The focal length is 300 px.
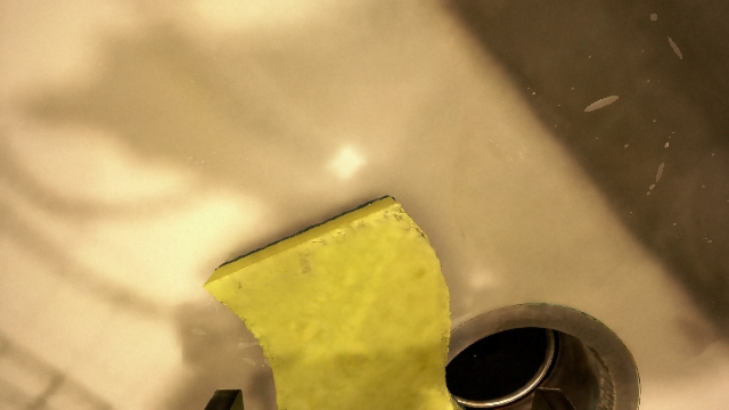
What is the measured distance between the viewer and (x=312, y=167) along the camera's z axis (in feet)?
0.365

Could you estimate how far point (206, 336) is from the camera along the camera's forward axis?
125 mm

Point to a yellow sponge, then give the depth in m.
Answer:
(367, 280), 0.103 m

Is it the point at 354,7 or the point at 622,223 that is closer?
the point at 354,7

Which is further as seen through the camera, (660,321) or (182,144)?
(660,321)

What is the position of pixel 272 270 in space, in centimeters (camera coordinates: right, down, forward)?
(-3.0, 2.2, 9.9)

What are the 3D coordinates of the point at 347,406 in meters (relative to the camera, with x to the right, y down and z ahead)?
(-0.006, 0.077, 0.115)

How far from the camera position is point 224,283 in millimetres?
99

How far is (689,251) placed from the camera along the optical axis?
126mm

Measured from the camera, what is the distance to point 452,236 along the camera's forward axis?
0.122 m

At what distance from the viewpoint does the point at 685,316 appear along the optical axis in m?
0.134

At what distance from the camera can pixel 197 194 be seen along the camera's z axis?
11.1 centimetres

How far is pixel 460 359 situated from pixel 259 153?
0.181 metres

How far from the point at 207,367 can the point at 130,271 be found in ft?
0.169

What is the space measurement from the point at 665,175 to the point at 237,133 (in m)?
0.164

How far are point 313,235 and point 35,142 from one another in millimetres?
103

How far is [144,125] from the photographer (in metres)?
0.106
